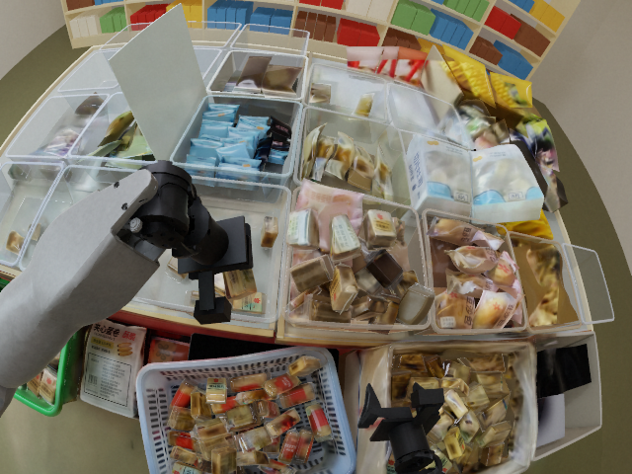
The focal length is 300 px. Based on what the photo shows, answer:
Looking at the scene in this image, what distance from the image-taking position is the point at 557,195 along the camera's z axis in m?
0.959

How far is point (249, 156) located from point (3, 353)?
2.231 feet

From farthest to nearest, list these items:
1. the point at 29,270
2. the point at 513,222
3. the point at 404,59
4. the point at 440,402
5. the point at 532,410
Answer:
the point at 404,59
the point at 513,222
the point at 532,410
the point at 440,402
the point at 29,270

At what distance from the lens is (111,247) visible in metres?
0.211

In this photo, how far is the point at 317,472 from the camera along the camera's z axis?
520 mm

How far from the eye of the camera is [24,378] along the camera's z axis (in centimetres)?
19.4

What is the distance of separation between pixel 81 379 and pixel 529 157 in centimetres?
187.2

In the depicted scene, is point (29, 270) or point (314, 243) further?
point (314, 243)

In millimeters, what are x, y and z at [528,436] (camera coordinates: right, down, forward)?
(539, 506, 489)

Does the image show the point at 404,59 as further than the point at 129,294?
Yes

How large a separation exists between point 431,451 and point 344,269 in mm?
340

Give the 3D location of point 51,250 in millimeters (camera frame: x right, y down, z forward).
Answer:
(-253, 13, 204)

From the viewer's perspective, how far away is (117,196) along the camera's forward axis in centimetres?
22.1

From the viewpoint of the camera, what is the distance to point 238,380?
2.063ft

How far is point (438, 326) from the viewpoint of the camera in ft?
1.808

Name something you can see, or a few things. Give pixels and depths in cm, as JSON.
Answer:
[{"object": "clear bin", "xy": [276, 36], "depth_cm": 112.3}, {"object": "red banded snack", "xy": [320, 419], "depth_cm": 60.8}]

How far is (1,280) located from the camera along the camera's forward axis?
49.1 cm

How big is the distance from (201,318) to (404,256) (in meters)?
0.485
